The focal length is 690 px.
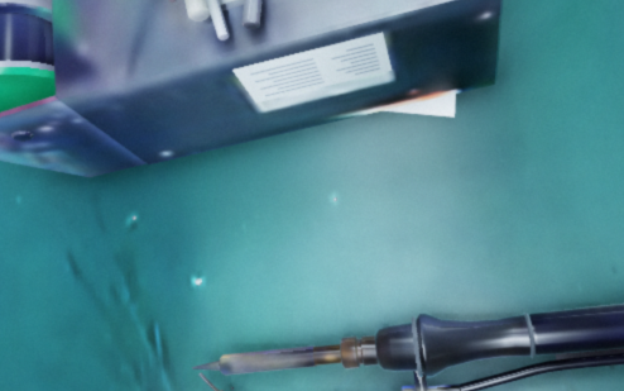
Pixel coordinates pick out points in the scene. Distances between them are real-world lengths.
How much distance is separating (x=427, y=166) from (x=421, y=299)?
0.056 m

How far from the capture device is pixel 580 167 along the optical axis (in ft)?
0.912

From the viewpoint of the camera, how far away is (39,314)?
1.026 feet

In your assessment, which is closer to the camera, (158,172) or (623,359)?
(623,359)

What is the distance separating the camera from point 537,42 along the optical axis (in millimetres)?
297

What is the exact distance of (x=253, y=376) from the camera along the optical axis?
0.931 ft

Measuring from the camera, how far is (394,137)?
299 mm

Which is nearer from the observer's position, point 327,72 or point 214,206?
point 327,72

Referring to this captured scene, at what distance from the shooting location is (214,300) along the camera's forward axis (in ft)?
0.973

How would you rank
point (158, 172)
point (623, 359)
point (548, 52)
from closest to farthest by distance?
1. point (623, 359)
2. point (548, 52)
3. point (158, 172)

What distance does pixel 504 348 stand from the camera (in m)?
0.250

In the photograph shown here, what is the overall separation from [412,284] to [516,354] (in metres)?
0.050

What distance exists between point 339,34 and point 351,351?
116mm

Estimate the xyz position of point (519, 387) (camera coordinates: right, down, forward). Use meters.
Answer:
(0.079, 0.073, 0.260)

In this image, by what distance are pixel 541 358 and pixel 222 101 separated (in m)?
0.157

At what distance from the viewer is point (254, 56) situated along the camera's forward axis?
240 millimetres

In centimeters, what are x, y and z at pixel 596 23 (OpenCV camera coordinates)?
(12.2, -7.4, 29.4)

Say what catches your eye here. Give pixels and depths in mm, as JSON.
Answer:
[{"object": "white paper slip", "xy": [436, 104], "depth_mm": 298}]
